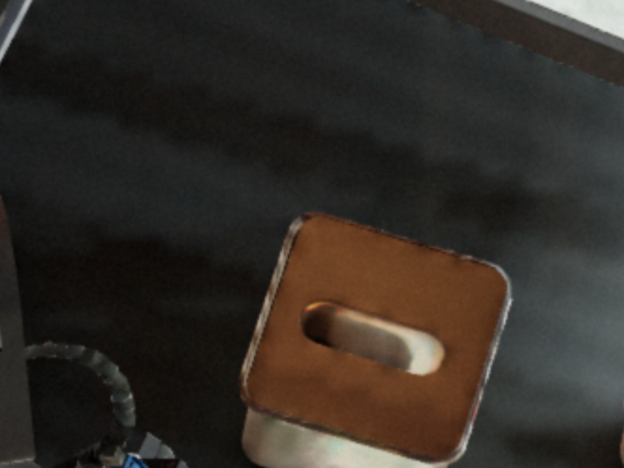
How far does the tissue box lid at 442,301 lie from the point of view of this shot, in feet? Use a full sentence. Along the camera's viewing axis, the tissue box lid at 442,301 is 9.4 ft out.
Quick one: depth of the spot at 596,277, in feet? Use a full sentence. In camera coordinates, the spot at 596,277 has a depth of 9.7 ft.
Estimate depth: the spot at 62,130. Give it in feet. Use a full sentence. The spot at 62,130 appears at a camera distance of 9.8 ft.
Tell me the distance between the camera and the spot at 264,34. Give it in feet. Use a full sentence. The spot at 264,34 appears at a camera distance of 9.9 ft.
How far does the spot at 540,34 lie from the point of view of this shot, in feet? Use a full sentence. Measured from the camera, the spot at 540,34 is 8.8 ft away.
